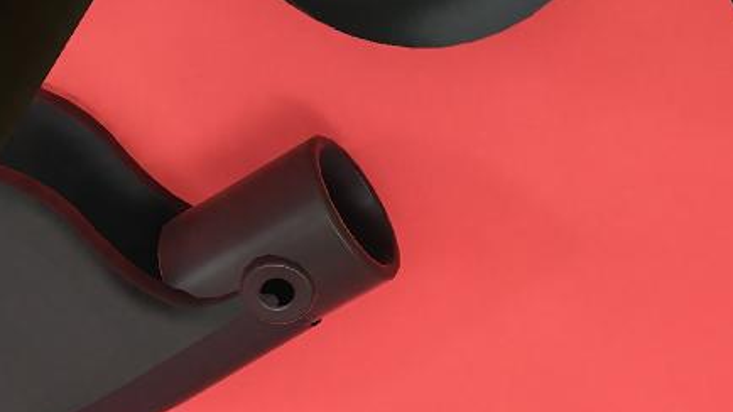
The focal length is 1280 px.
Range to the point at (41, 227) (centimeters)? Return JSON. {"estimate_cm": 15.0}
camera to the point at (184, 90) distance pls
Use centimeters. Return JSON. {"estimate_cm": 16.9}
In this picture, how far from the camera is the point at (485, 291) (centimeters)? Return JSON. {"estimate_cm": 18.3}
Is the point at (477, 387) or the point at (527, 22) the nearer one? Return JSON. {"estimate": "point at (527, 22)"}
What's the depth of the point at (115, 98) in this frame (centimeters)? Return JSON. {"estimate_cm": 17.0}
